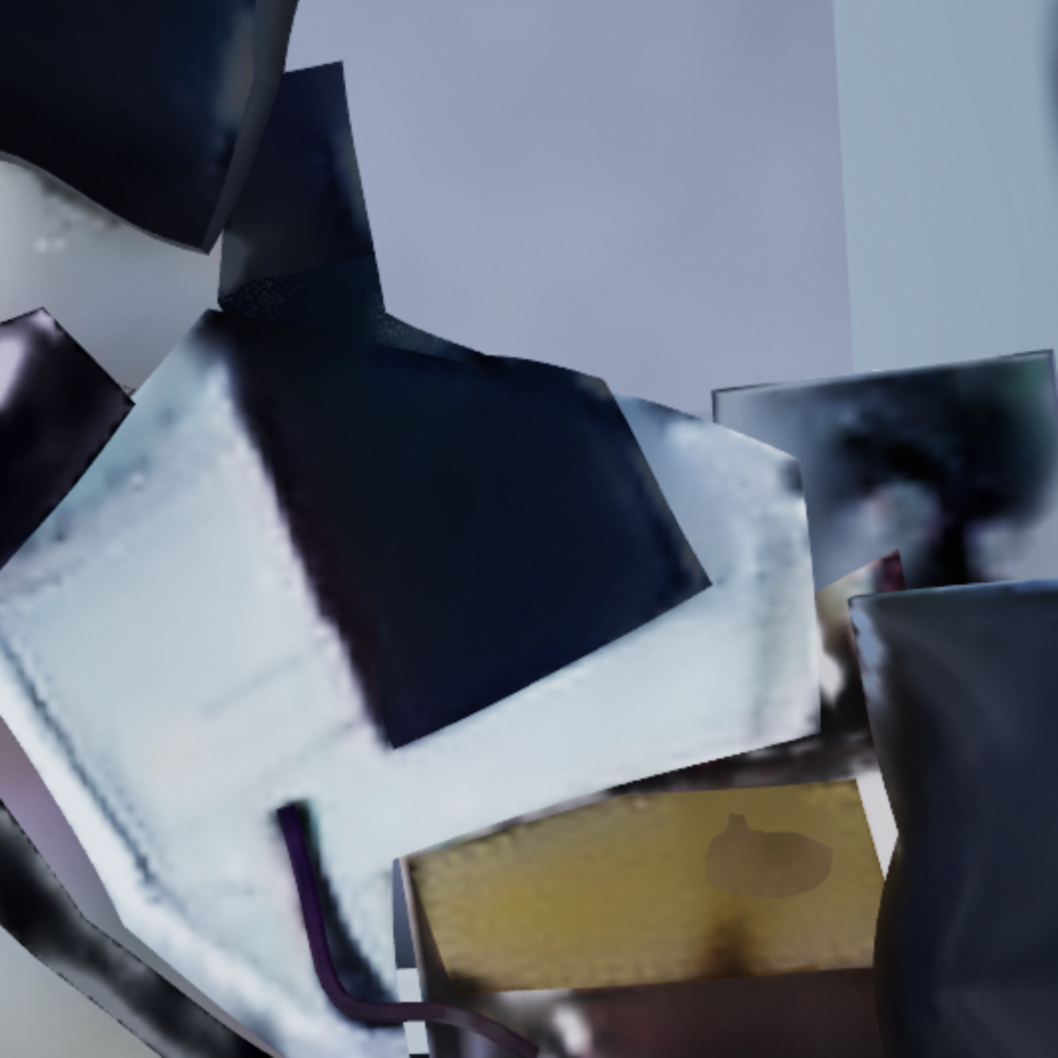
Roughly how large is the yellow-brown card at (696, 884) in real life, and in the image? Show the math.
Real span ~ 11.6 cm
Endpoints: (423, 904), (882, 872)
Apparent span = sqrt((882 - 423)**2 + (904 - 872)**2) = 460 px
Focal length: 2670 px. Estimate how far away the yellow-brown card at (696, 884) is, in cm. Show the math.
Depth = focal length * real span / apparent span = 2670 * 11.6 / 460 = 67.3 cm
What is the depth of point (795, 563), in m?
0.661
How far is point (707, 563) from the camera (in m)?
0.664
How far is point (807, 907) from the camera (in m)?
0.675
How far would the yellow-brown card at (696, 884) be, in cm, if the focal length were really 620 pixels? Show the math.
Depth = focal length * real span / apparent span = 620 * 11.6 / 460 = 15.6 cm
